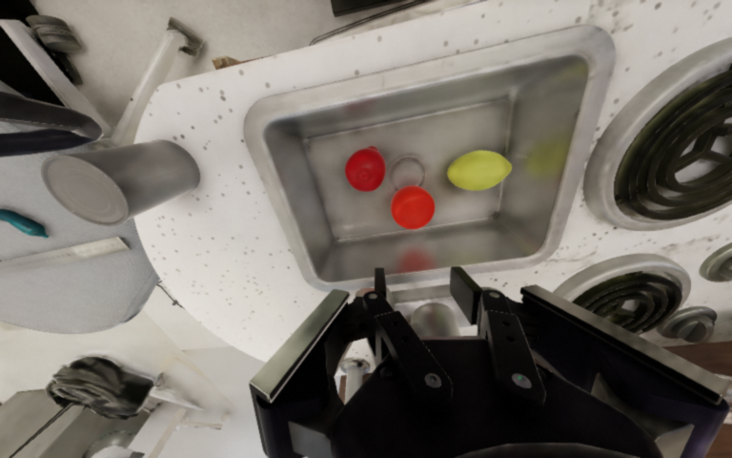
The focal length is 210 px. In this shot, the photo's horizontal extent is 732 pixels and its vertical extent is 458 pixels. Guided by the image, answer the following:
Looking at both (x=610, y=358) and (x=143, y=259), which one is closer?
(x=610, y=358)

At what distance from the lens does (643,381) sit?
64 millimetres

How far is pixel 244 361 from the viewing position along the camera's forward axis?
1.329 metres

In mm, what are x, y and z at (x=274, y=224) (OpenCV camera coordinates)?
(-87, -4, 201)

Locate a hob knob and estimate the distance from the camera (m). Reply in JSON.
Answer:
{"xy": [697, 326], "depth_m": 0.244}

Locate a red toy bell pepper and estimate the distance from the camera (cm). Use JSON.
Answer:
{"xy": [361, 171], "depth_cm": 19.2}

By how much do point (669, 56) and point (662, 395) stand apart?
20.7 centimetres

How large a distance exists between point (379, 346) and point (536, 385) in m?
0.055

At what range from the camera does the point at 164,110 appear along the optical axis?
6.13 inches

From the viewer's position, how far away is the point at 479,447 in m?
0.053

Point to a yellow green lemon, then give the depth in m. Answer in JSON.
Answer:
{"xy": [479, 177], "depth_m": 0.205}

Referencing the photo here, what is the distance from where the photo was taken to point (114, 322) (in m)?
0.430

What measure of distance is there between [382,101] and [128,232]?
0.419m

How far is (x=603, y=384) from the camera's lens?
7.1 centimetres

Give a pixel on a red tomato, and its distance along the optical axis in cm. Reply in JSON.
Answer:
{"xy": [407, 203], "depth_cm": 21.7}

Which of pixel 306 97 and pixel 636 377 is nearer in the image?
pixel 636 377

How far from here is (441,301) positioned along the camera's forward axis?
22.3 cm

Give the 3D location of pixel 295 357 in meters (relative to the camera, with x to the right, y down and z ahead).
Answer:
(-0.024, 0.044, 0.074)

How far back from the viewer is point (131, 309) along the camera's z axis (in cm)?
42.0

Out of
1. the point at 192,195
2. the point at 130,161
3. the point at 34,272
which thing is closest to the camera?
the point at 130,161

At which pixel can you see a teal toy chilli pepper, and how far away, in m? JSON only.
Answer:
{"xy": [29, 228], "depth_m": 0.298}

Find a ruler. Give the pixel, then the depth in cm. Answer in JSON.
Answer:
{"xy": [27, 263], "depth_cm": 34.6}

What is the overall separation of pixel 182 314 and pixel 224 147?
137.7cm
